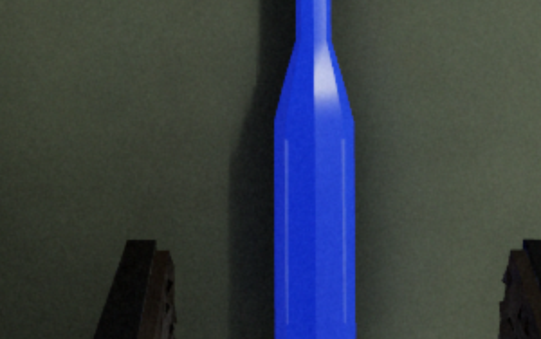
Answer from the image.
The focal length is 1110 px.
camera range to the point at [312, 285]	19.9cm
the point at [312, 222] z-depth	19.8cm
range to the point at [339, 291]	20.0cm
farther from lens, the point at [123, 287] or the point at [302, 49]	The point at [302, 49]
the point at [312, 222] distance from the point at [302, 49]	3.1cm
